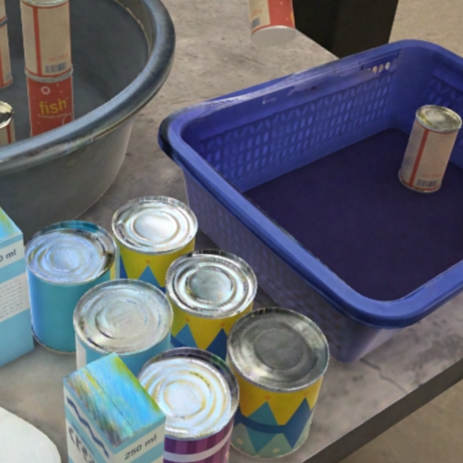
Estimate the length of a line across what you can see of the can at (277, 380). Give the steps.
Actual span: about 11.3 cm
Endpoints: (277, 307), (277, 459)
Span in pixels = 459 - 307 = 152 px
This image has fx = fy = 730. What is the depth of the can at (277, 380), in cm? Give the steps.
Distance = focal length * actual span / span in pixels = 730 * 11.3 / 152 = 54.3 cm
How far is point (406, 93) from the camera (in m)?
0.916
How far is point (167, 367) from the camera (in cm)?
51.2
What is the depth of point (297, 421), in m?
0.530
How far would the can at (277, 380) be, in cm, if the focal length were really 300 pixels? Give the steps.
Distance = focal length * actual span / span in pixels = 300 * 11.3 / 152 = 22.3 cm
